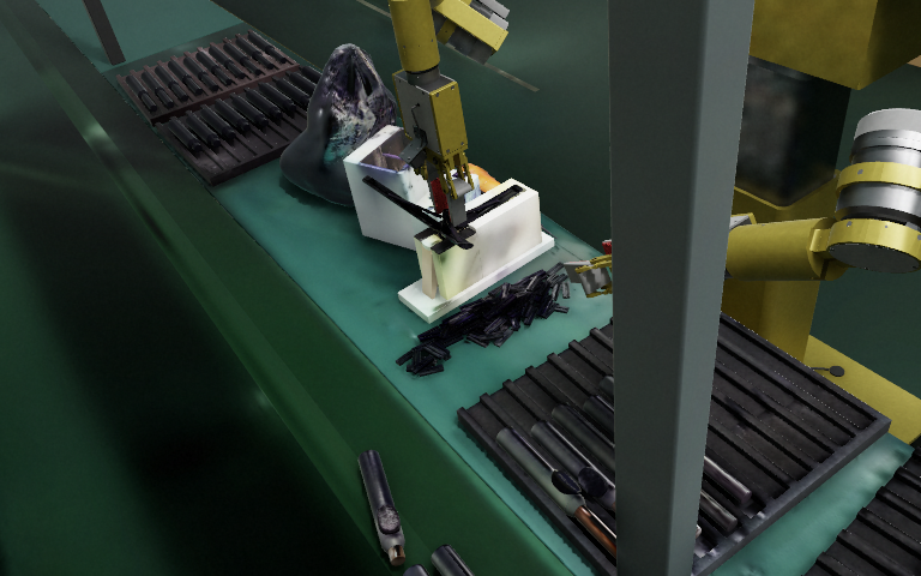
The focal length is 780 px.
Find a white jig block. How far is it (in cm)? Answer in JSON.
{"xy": [518, 220], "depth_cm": 116.0}
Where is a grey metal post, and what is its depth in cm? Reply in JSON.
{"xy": [667, 107], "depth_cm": 33.2}
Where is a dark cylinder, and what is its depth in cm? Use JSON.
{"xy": [270, 93], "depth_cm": 171.3}
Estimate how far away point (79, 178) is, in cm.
162.7
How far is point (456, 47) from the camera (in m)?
1.184
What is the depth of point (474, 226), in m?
1.115
